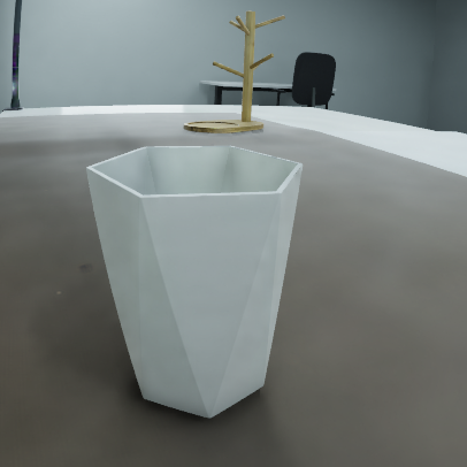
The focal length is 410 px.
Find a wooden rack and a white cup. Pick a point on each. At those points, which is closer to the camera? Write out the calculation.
Wooden rack: at (247, 112), depth: about 101.7 cm
White cup: at (216, 267), depth: about 13.2 cm
Compare the depths: 13.2 < 101.7
Closer to the camera: white cup
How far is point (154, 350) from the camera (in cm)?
14.6
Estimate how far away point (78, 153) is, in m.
0.653
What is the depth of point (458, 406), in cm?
16.3
